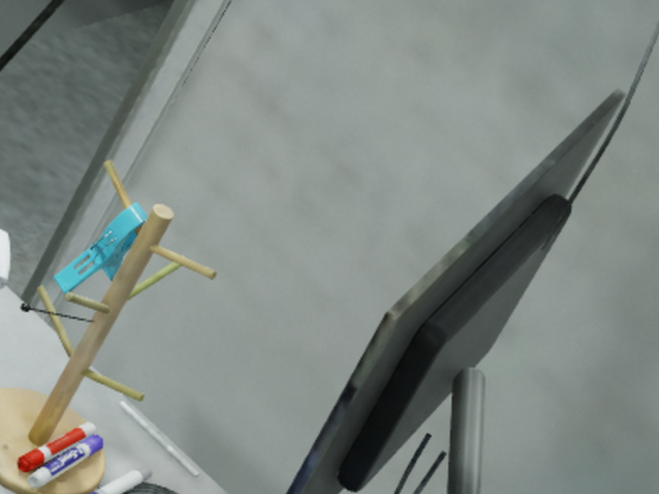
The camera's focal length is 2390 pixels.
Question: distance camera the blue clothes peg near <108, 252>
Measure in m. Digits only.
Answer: 2.47

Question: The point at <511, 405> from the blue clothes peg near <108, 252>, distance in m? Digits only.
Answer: 0.84

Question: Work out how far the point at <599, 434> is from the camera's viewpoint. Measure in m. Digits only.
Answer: 3.07

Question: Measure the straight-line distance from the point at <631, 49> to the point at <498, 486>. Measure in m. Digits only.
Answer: 0.63

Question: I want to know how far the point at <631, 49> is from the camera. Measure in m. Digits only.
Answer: 2.91

